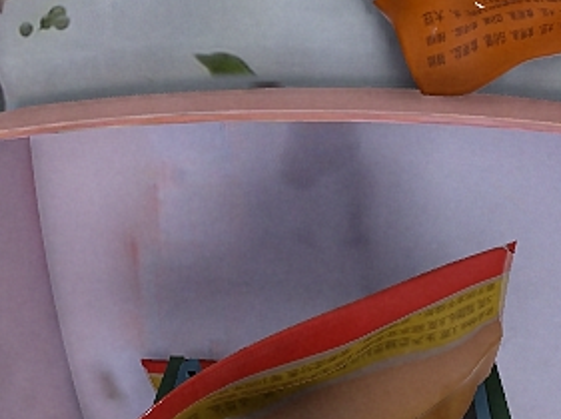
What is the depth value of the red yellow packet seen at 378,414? 99 millimeters
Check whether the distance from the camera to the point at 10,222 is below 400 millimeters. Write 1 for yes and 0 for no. 1
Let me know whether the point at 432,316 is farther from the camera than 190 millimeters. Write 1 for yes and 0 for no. 0
